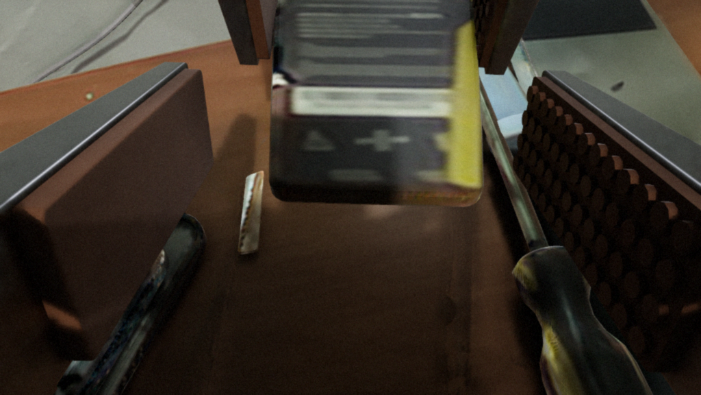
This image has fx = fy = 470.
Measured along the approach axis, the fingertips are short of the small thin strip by 3.8 centimetres.
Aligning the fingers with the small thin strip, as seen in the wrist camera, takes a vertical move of 4.3 centimetres down.
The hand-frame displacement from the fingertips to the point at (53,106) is 11.7 centimetres left, 2.5 centimetres down and 7.6 centimetres forward.
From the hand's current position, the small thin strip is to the left.
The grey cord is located 34.2 centimetres from the end effector's fingertips.
